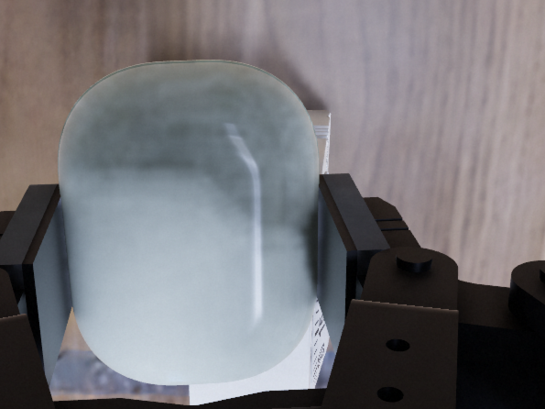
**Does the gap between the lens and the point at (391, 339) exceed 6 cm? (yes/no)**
Yes

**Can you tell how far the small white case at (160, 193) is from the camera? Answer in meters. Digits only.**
0.137

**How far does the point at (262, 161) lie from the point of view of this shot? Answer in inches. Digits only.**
5.4

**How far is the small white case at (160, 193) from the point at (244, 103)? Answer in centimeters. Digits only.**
2.0

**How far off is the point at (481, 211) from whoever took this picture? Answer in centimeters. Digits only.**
29.9

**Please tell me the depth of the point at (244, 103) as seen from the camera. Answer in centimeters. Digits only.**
13.5

